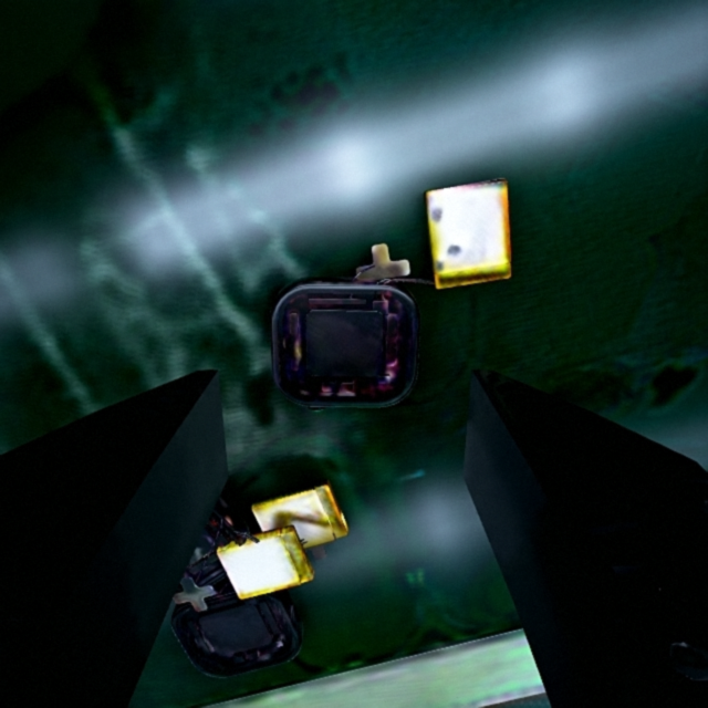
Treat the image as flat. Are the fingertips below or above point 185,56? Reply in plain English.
In the image, the fingertips are below point 185,56.

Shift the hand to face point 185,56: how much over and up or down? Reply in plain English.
In the wrist camera view, aligning the jaws with point 185,56 takes a move of 4.4 centimeters left and 8.4 centimeters up.

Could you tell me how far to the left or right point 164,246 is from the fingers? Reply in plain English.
The TCP must translate sideways to align with point 164,246, by 5.7 centimeters left.

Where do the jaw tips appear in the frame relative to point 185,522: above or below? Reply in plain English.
In the frame, the jaw tips are above point 185,522.

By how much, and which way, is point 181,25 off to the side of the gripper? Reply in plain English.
Compared with the fingertips, point 181,25 sits off to the side by 4.5 centimeters left.

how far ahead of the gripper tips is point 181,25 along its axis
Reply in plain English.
The fingertips would draw level with point 181,25 after a forward move of 5.3 centimeters.

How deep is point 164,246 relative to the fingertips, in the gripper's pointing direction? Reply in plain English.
Moving straight along its axis, the tool tip reaches the level of point 164,246 after 5.3 centimeters.

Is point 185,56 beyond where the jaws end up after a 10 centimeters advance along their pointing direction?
No

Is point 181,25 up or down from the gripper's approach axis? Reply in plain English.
To aim directly at point 181,25, the end effector must shift, in its own frame, up.

